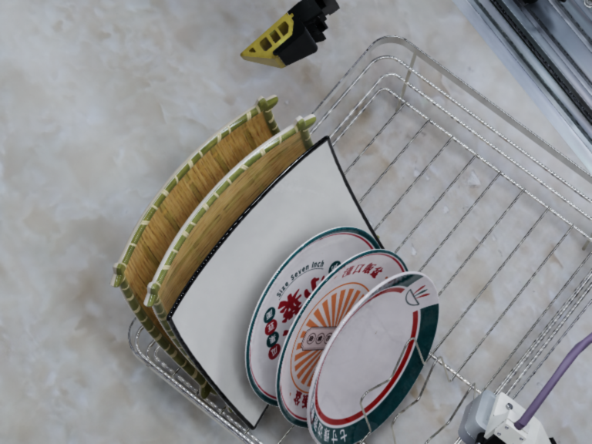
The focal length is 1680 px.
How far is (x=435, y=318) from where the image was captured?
1569 mm

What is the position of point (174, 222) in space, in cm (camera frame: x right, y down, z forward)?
(-10.6, 0.0, 147.3)

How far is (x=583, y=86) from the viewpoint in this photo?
67.64 inches

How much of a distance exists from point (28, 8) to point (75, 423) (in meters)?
0.44

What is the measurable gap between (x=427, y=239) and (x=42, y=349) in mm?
391

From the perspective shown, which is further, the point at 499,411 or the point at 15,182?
the point at 15,182

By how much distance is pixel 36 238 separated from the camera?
1.66m

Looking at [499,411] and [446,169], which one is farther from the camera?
[446,169]

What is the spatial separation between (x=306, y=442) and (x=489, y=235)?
27.6 cm

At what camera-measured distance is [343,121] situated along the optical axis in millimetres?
1641

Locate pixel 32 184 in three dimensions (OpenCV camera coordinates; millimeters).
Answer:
(-262, -37, 1675)

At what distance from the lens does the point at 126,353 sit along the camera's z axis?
161.9 centimetres

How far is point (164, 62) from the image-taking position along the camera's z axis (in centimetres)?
172.1

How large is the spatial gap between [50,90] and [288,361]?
1.364 feet

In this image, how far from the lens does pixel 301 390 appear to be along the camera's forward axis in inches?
60.12

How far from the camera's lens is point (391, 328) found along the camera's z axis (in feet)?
5.06

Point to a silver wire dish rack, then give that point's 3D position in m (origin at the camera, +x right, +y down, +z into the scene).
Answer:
(453, 79), at (0.150, -0.135, 1.600)

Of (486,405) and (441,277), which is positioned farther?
(441,277)
